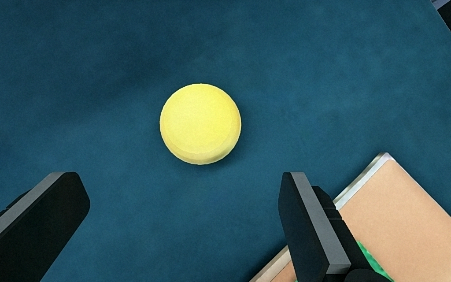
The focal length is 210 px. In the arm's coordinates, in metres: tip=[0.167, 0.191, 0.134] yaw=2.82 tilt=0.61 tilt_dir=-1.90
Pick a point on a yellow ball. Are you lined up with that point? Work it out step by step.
Yellow ball: at (202, 108)
Spot straight below the gripper: (201, 171)
Gap right in the image ≈ 0.006 m
Gap up in the image ≈ 0.037 m
Image right, in the arm's axes = (cos(yaw), sin(yaw)) = (cos(2.82), sin(2.82)) = (-0.949, 0.316)
Image up, in the arm's axes = (-sin(yaw), cos(yaw)) = (-0.316, -0.949)
Move = gap right · image right + gap up · image up = 0.006 · (-0.949, 0.316) + 0.037 · (-0.316, -0.949) = (-0.017, -0.033) m
New position = tip + move = (0.167, 0.191) + (-0.017, -0.033) = (0.150, 0.158) m
Distance to move = √((-0.017)² + (-0.033)²) = 0.037 m
Lined up (within 0.02 m)? 0.037 ≥ 0.02, so no
